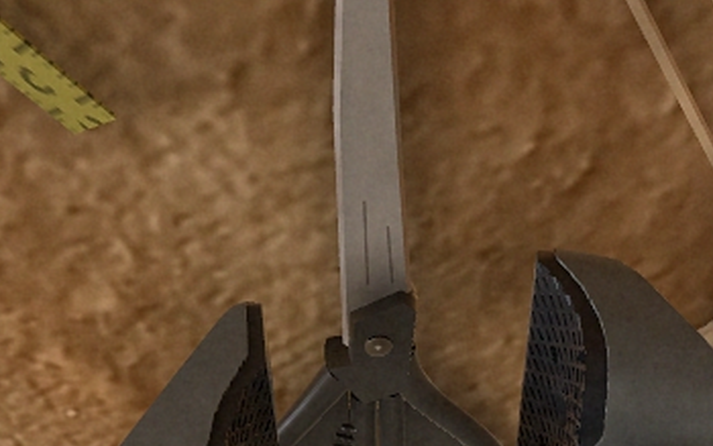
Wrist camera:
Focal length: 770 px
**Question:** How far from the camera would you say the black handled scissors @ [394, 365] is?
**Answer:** 14.7 cm

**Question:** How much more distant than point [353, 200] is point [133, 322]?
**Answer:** 2.4 cm

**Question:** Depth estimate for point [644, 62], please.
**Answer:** 12.1 cm

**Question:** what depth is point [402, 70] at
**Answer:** 11.9 cm

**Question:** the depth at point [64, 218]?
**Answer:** 13.3 cm

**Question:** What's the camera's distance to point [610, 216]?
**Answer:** 14.1 cm

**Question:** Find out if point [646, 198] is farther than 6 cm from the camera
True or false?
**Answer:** True

